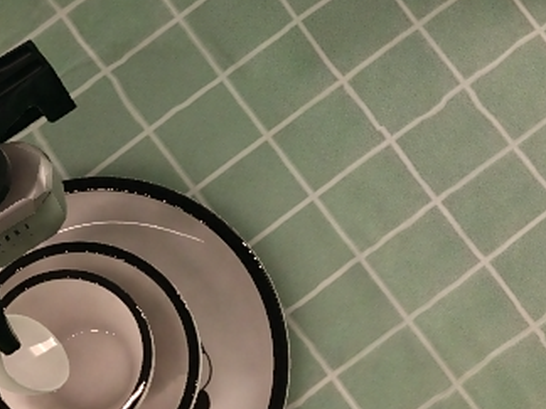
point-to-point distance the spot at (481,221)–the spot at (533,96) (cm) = 7
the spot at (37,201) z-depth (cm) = 42
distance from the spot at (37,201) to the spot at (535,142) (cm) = 42
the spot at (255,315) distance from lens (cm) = 77
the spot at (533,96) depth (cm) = 79
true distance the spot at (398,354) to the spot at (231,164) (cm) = 13
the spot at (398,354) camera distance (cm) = 77
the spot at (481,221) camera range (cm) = 78
